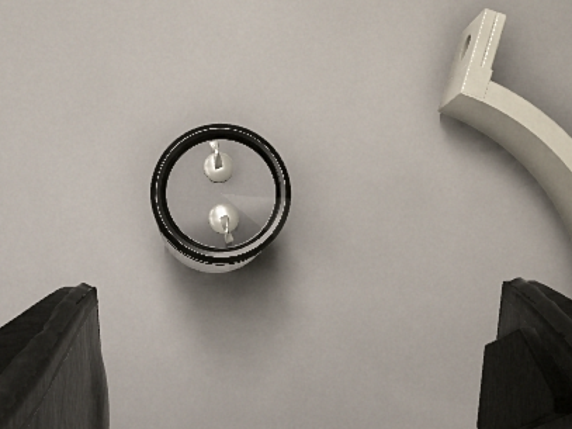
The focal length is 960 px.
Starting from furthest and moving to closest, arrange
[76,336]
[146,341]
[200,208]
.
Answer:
[146,341] → [200,208] → [76,336]

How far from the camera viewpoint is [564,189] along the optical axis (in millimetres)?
229

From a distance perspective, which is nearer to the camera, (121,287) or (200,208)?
(200,208)

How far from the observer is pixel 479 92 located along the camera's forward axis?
220 mm

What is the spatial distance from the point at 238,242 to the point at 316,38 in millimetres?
72

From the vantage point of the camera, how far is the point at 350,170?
0.236m

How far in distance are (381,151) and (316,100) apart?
20 mm

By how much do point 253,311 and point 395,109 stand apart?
0.201 ft

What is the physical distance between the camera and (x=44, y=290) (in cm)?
22.5

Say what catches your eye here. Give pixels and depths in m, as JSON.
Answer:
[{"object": "black cylindrical capacitor", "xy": [221, 200], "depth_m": 0.189}]

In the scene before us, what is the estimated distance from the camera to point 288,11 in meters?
0.238

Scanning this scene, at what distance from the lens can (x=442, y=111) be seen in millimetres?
238

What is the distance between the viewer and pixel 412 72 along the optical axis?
24.0cm

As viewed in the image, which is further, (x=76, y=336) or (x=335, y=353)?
(x=335, y=353)

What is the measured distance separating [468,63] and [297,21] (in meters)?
0.045

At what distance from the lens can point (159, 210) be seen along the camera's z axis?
0.186 meters

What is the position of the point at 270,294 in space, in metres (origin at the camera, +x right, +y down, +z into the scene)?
(-0.004, 0.019, 0.230)

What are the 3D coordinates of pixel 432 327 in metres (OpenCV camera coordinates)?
(0.036, 0.027, 0.234)
